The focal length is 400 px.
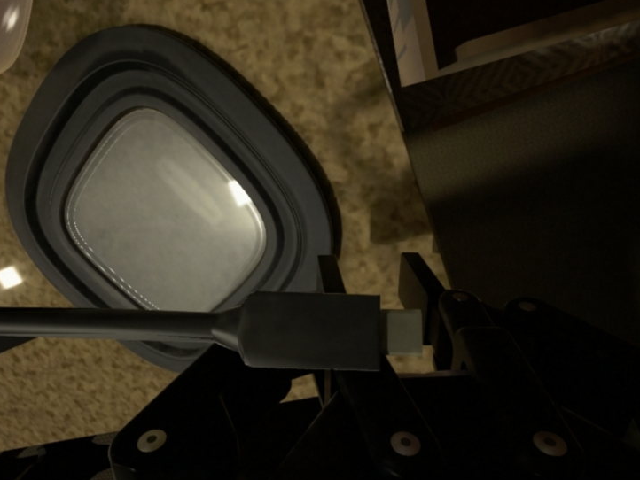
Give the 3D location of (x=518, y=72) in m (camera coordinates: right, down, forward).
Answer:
(0.174, -0.147, 0.353)

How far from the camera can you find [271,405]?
11.5cm

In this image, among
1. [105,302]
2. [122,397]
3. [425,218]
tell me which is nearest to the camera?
[425,218]

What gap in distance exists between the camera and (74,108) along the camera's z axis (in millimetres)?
203

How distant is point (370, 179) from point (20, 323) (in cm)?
15.1

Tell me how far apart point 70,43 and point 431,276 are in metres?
0.205

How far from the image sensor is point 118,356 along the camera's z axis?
0.881ft

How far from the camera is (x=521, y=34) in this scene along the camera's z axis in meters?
0.086

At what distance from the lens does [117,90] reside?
19.7cm

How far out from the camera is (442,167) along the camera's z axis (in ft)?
3.275

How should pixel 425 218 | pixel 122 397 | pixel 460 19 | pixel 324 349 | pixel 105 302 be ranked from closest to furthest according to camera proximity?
pixel 324 349, pixel 425 218, pixel 105 302, pixel 122 397, pixel 460 19

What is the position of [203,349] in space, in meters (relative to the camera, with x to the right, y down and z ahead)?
(-0.071, 0.067, 0.241)

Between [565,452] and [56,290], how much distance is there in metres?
0.287

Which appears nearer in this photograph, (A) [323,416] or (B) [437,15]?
(A) [323,416]

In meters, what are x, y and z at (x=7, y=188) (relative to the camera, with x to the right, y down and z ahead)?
(-0.177, -0.029, 0.223)

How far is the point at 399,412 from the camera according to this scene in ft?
0.242

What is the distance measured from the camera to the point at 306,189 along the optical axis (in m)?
0.190

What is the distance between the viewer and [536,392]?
8.0 cm

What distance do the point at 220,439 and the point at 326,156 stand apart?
0.141 m

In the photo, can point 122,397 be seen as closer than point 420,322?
No

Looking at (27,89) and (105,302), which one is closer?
(27,89)

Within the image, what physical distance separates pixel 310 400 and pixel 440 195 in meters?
0.687

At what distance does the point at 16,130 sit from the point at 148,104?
90 mm
